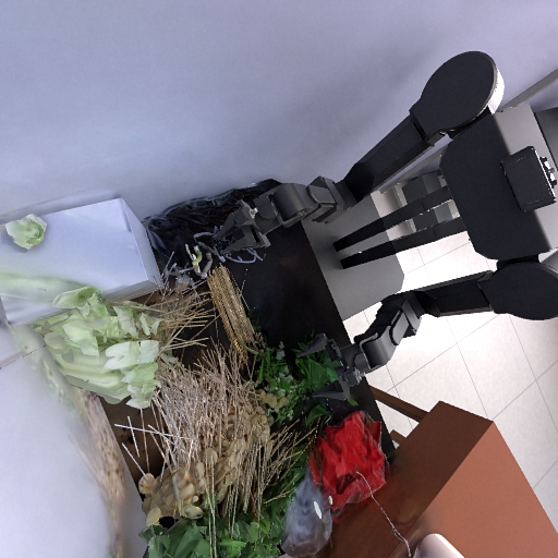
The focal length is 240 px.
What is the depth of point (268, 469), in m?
0.706
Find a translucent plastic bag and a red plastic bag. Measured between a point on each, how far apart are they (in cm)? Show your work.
Translucent plastic bag: at (301, 513), depth ≈ 71.4 cm
Red plastic bag: at (330, 470), depth ≈ 73.4 cm
Difference across the image ≈ 14.6 cm
Depth difference = 73.4 − 71.4 = 2.0 cm
Straight-line distance = √(difference across the image² + depth difference²) = √(14.6² + 2.0²) = 14.7 cm
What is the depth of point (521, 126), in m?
0.430
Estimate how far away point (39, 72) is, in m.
0.260
